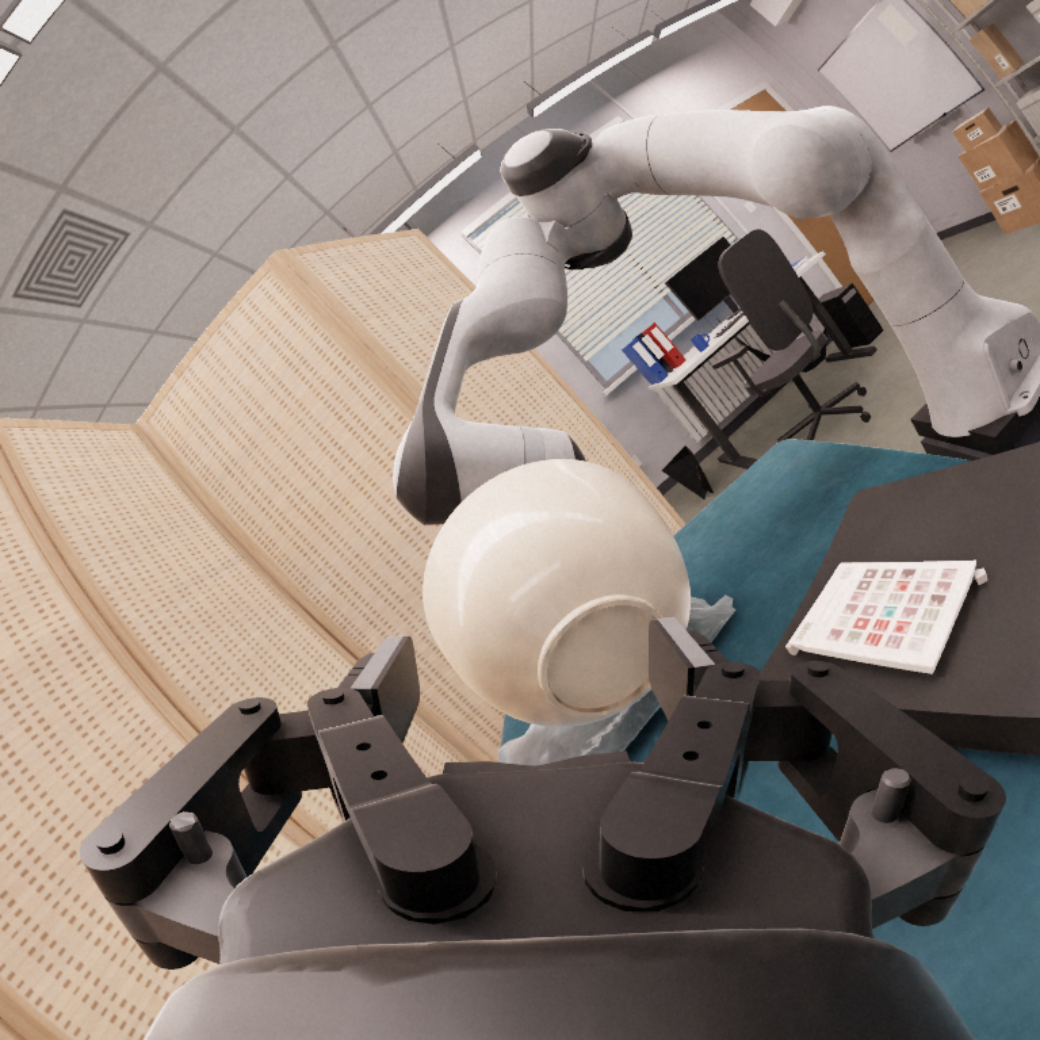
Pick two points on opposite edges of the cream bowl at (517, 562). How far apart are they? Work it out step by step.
Real span ≈ 10.4 cm
Opposite edges: (484, 483), (632, 705)
Span in the image = sqrt((632 - 484)^2 + (705 - 483)^2) = 267 px
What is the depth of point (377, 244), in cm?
112.2
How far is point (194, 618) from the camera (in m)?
0.746
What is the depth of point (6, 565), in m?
0.439
